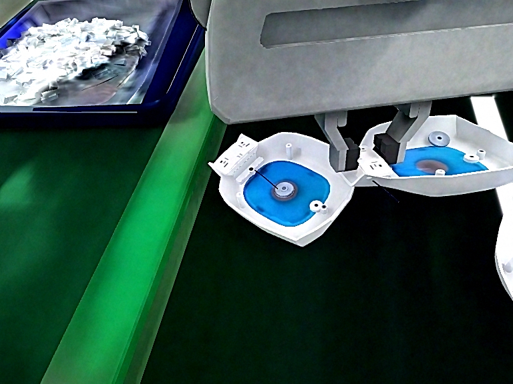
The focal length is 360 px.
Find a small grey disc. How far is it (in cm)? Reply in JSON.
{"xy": [434, 140], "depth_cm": 28.4}
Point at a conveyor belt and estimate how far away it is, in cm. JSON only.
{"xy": [172, 274], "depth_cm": 26.4}
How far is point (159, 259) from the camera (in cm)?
26.1
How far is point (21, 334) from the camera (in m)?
0.245
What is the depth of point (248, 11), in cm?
17.1
